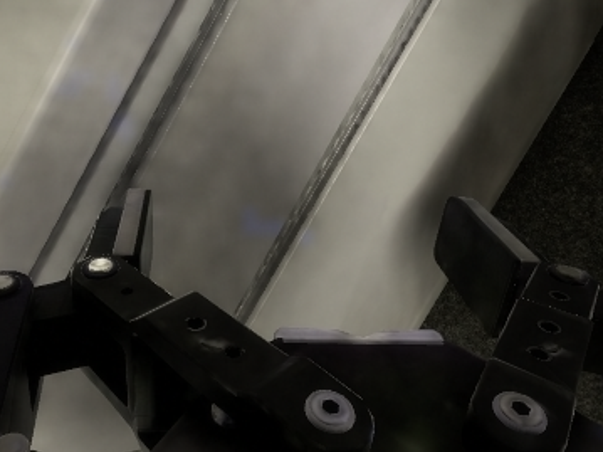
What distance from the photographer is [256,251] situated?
0.358m

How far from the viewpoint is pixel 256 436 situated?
0.251 feet

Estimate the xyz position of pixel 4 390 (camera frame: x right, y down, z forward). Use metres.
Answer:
(-0.045, 0.025, 0.078)

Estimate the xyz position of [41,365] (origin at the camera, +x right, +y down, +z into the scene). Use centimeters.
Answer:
(-5.2, 2.8, 10.4)

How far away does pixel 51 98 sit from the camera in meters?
0.181

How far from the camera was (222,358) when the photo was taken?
0.271 ft

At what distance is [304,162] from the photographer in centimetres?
35.3

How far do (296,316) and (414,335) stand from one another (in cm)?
36.8

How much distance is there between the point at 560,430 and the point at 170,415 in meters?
0.064

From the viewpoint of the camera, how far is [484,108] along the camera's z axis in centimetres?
59.5

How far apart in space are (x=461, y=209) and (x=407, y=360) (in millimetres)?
69

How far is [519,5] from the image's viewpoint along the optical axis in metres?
0.527

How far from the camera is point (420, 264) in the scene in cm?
70.1

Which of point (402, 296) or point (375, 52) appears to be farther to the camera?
point (402, 296)

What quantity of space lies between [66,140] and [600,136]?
943 millimetres

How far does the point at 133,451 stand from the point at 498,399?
0.340 metres

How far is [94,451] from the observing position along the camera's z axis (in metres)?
0.321

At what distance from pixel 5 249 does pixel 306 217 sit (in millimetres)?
238

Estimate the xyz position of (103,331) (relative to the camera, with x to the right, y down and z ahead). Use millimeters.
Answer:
(-41, 22, 108)
